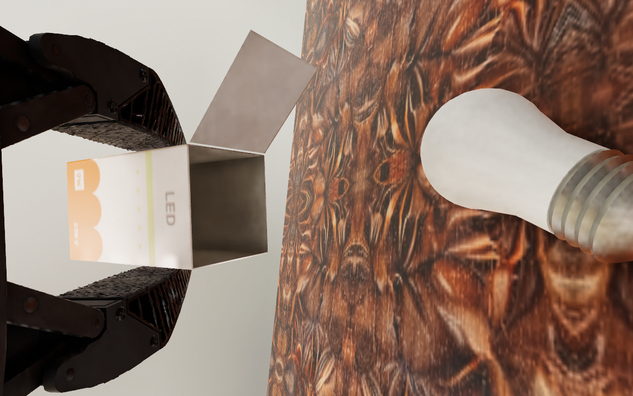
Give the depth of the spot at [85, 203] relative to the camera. 18.1cm
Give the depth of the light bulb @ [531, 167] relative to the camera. 10.2cm
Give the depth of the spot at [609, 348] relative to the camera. 10.4cm
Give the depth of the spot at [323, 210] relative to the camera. 31.9cm
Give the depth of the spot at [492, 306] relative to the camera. 14.3cm
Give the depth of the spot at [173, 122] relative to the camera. 16.9cm
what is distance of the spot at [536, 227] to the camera 13.0cm
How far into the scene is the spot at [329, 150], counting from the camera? 32.7cm
